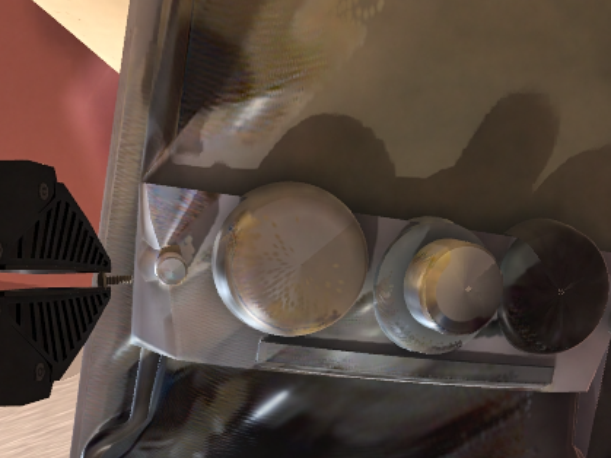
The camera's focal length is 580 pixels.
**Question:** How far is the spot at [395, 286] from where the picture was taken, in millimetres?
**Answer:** about 231 millimetres

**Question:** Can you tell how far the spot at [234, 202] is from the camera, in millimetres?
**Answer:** about 223 millimetres

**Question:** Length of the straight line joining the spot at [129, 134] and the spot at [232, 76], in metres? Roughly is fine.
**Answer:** about 0.05 metres

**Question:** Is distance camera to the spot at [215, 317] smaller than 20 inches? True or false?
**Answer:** true

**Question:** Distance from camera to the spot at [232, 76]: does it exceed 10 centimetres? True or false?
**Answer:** true

